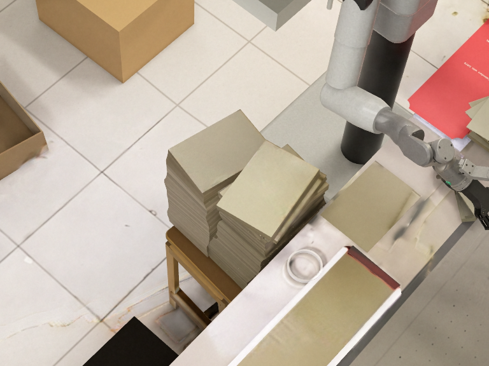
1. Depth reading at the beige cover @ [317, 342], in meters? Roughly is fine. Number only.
2.5
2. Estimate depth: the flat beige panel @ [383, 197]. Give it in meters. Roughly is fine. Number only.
2.8
